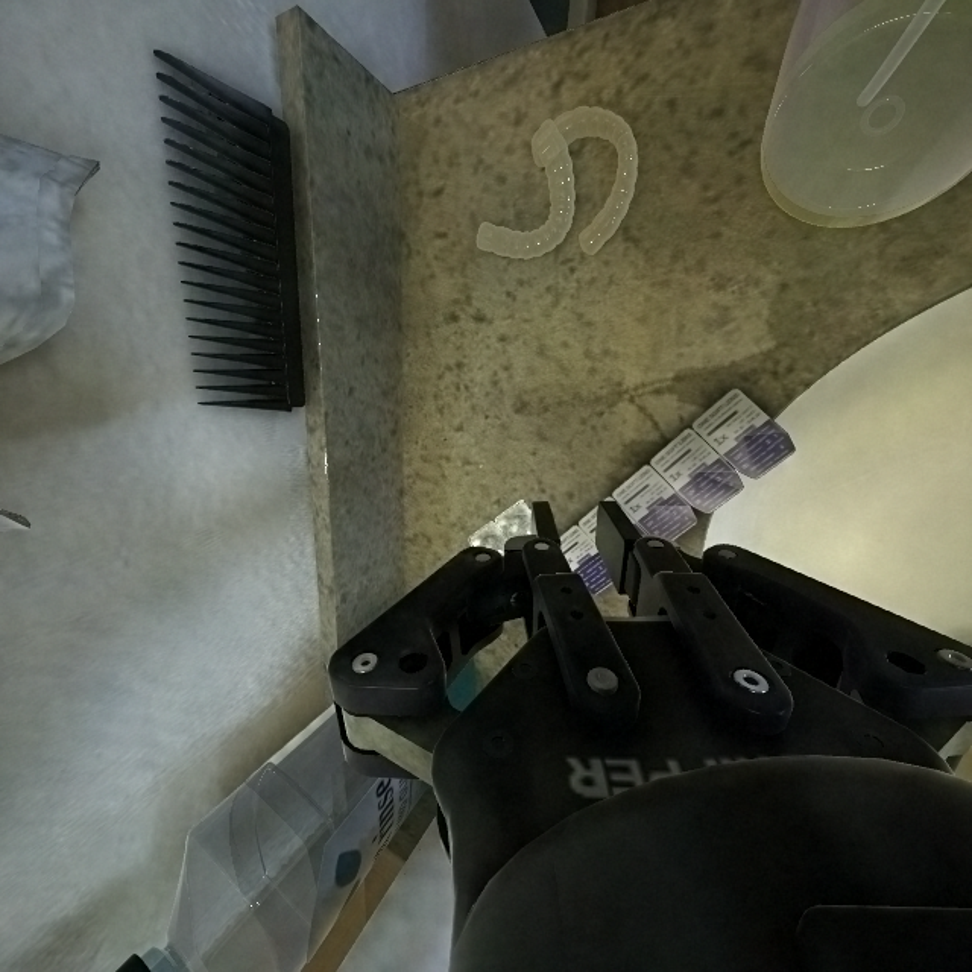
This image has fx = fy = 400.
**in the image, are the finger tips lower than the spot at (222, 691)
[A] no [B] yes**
A

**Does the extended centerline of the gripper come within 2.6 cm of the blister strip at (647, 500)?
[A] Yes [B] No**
B

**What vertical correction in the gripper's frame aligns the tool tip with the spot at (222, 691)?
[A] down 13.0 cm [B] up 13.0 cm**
A

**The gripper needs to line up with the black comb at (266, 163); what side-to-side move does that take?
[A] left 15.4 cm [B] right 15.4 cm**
A

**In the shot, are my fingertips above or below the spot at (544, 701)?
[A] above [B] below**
A

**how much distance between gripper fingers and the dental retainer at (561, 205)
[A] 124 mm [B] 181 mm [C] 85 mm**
B

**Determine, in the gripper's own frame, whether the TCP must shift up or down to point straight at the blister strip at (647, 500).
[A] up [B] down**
B

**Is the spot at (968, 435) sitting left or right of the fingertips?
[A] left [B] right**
B

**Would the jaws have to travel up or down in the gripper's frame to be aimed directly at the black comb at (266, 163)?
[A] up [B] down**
A

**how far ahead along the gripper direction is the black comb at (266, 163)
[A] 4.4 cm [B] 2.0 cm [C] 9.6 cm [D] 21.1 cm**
C

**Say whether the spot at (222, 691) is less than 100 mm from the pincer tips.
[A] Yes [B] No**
B

